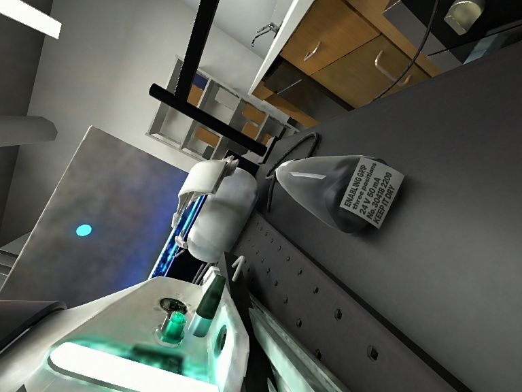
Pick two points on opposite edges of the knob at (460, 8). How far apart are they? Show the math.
Physical span ≈ 3.9 cm
Edges: (453, 3), (475, 20)
Apparent span = √((475 − 453)² + (20 − 3)²) = 28 px
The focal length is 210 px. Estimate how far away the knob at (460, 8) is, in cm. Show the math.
Distance from the camera = focal length × physical span / apparent span = 210 × 3.9 / 28 = 29.2 cm
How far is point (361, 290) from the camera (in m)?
0.124
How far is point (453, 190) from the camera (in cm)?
10.3
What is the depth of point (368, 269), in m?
0.126
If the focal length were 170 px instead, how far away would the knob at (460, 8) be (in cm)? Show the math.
Distance from the camera = focal length × physical span / apparent span = 170 × 3.9 / 28 = 23.7 cm
